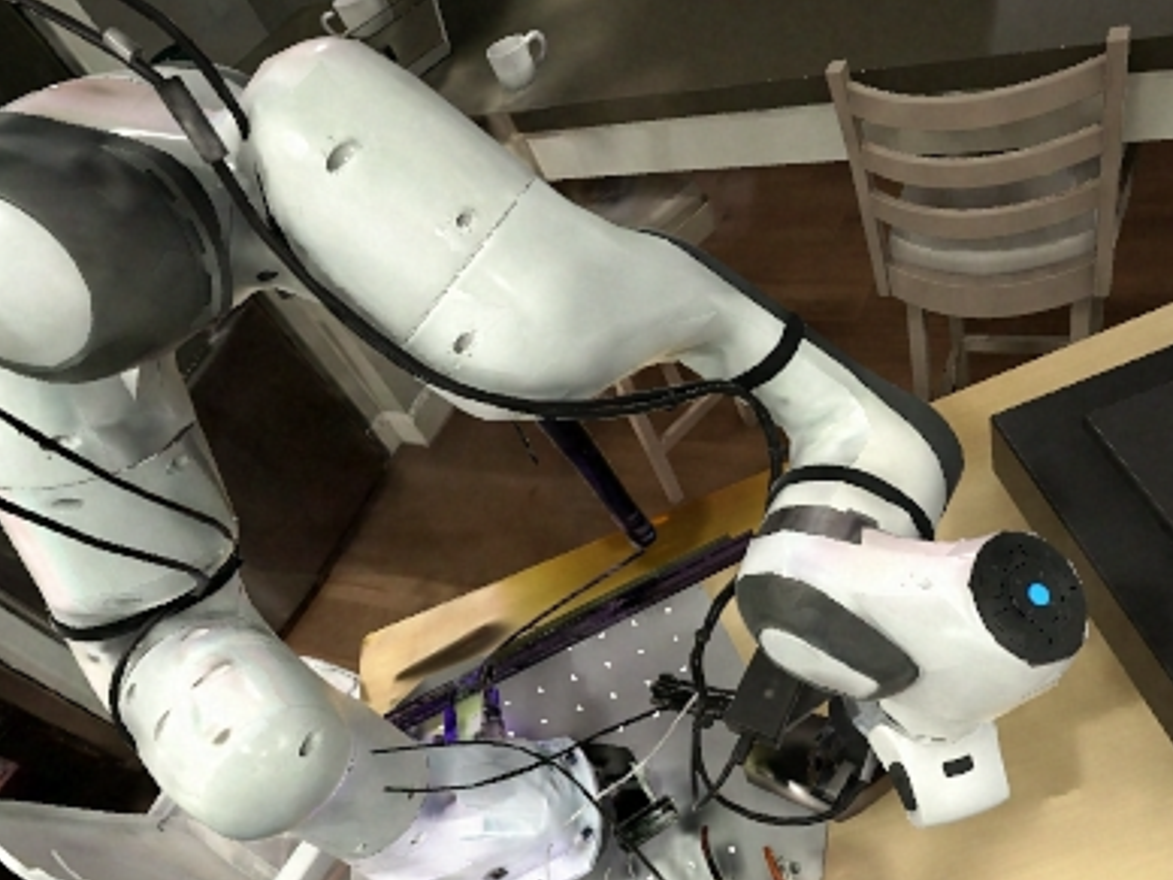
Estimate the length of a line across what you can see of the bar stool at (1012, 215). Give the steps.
Physical size ≈ 40.6 cm
Edges: (865, 233), (1127, 202)
Size in pixels = sqrt((1127 - 865)^2 + (233 - 202)^2) = 264 px
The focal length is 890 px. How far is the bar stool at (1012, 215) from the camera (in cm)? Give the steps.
Distance = focal length * physical size / size in pixels = 890 * 40.6 / 264 = 136.9 cm
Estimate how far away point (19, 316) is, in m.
0.33
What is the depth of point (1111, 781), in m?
0.76
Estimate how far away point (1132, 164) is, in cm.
142.9
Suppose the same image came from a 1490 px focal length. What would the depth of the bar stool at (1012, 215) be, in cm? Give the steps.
Distance = focal length * physical size / size in pixels = 1490 * 40.6 / 264 = 229.1 cm
